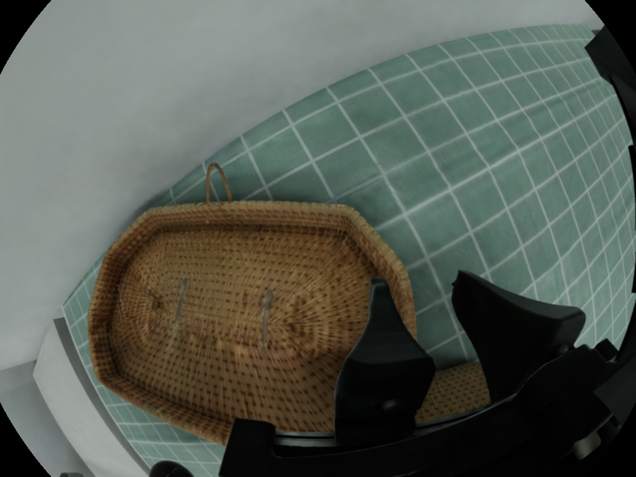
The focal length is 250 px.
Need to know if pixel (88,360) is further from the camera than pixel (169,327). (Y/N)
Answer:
Y
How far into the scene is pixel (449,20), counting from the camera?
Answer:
150 mm
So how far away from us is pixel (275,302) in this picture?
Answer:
167 mm
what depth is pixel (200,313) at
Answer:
168 mm
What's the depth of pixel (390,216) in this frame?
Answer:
193 mm
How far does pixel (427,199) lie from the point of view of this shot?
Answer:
188 mm
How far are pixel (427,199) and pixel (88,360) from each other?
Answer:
545 mm
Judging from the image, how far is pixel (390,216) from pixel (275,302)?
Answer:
112 mm
